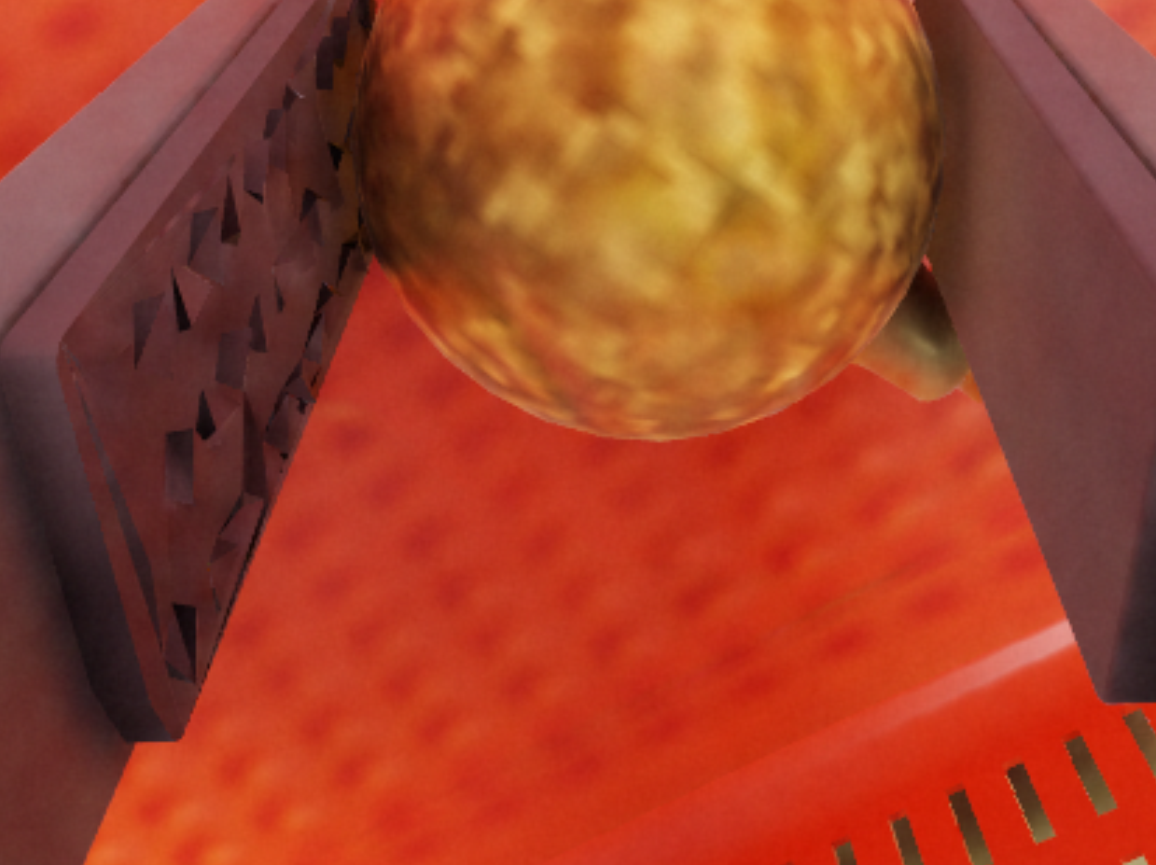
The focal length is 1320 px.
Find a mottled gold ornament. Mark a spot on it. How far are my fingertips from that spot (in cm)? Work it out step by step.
Where the fingertips would meet: pixel (651, 74), depth ≈ 9.7 cm
Mottled gold ornament: pixel (547, 113), depth ≈ 7.0 cm
Ahead = object depth − fingertip depth = 7.0 − 9.7 = -2.7 cm
Right of the fingertips ≈ -0.4 cm
Down from the fingertips ≈ 0.8 cm
Straight-line distance = √(ahead² + right² + down²) = √((-2.7)² + (-0.4)² + 0.8²) = 2.8 cm
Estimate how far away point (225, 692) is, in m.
0.160
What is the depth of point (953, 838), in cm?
15.1
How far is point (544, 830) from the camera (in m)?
0.167
